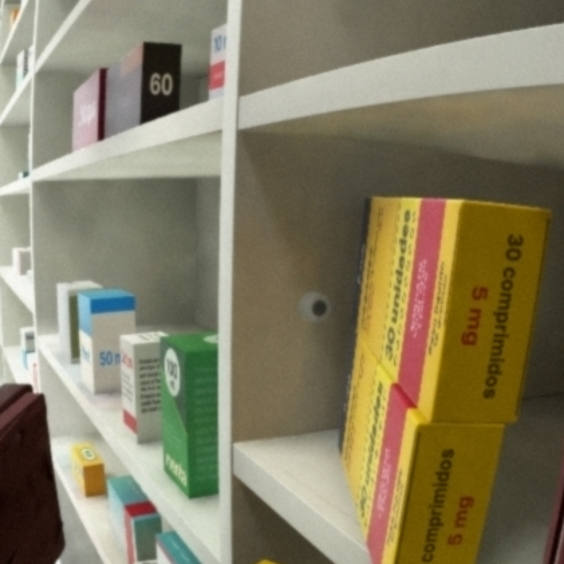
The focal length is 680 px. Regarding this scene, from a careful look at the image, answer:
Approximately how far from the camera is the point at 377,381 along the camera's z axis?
0.208 metres

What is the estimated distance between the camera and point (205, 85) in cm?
90.0

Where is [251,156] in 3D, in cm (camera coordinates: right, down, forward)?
(-1.2, -5.0, 26.8)

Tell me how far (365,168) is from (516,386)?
0.160m

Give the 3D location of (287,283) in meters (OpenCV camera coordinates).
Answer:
(0.002, 0.001, 0.283)

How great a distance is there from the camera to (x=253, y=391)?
28.2 cm

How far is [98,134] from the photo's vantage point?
51.2 centimetres

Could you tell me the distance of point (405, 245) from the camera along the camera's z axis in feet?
0.636

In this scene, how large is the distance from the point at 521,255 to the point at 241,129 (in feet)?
0.466

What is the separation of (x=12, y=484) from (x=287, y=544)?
25.8cm

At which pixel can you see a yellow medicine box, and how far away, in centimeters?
(430,551), 15.8 centimeters

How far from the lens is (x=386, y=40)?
11.42 inches

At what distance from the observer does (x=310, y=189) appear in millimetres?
282

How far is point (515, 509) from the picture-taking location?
0.721 feet

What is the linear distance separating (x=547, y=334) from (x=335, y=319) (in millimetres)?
142
